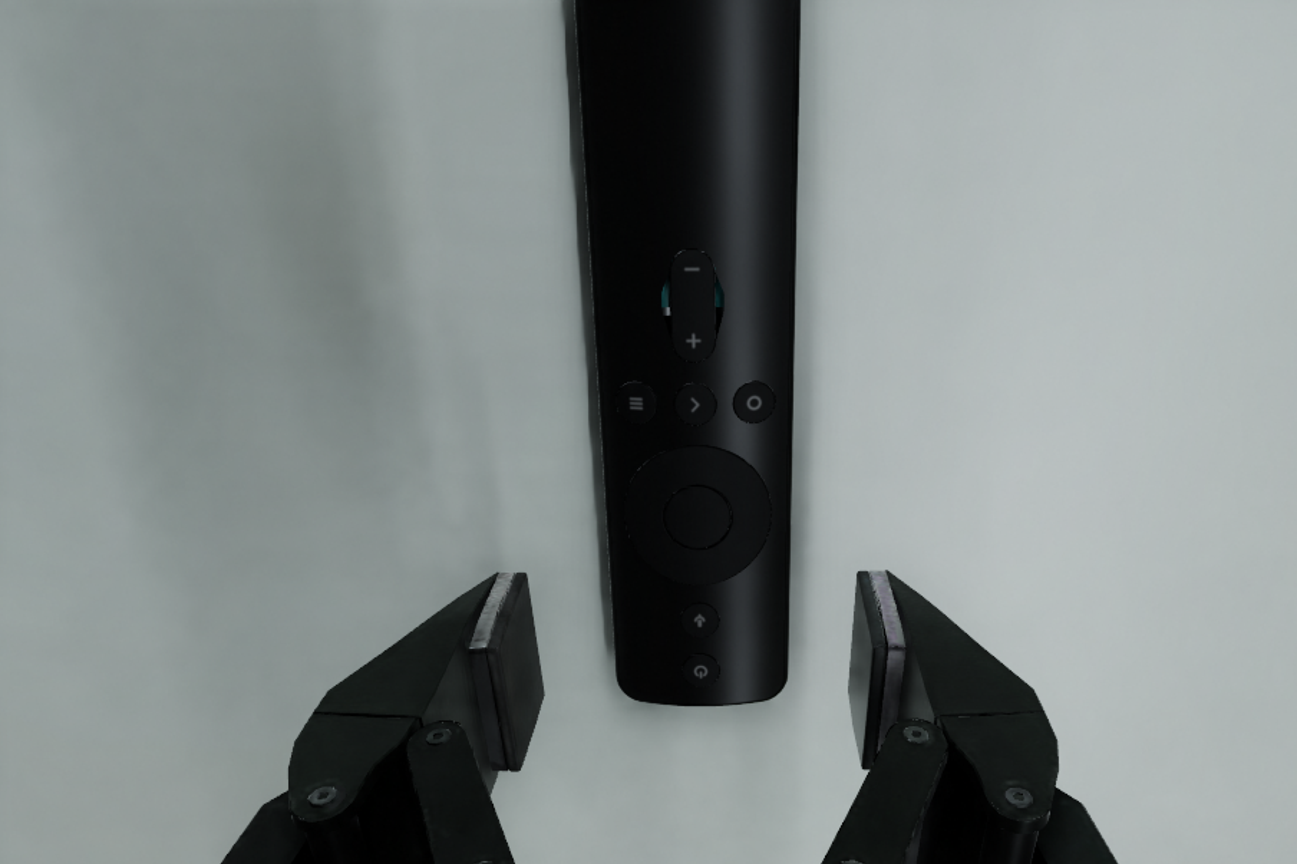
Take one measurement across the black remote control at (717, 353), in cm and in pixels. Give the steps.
Physical size ≈ 3.7 cm
Edges: (595, 353), (794, 353)
Size in pixels = 794 - 595 = 199 px
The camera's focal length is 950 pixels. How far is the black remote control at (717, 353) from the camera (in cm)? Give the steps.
Depth = focal length * physical size / size in pixels = 950 * 3.7 / 199 = 17.7 cm
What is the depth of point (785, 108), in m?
0.159
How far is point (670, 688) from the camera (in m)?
0.199
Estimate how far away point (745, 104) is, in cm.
15.7
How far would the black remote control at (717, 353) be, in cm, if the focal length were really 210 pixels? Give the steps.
Depth = focal length * physical size / size in pixels = 210 * 3.7 / 199 = 3.9 cm
